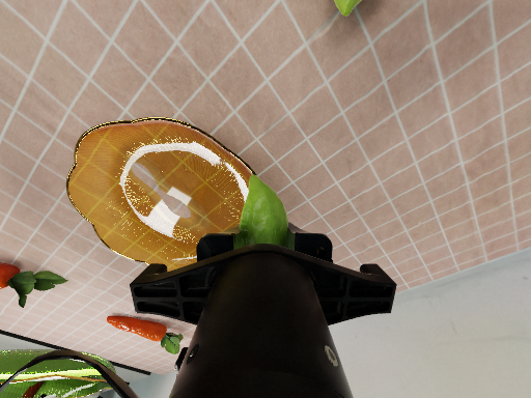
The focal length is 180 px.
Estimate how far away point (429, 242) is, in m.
0.324
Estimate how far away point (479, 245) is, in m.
0.328
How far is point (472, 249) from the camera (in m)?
0.334
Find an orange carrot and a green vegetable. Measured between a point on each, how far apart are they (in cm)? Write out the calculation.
Orange carrot: at (22, 284), depth ≈ 34.4 cm
Green vegetable: at (255, 218), depth ≈ 14.0 cm
Offset in the image plane ≈ 46.8 cm
Depth offset = 34.4 - 14.0 = 20.4 cm
Straight-line distance = sqrt(offset in the image plane^2 + depth offset^2) = sqrt(46.8^2 + 20.4^2) = 51.1 cm
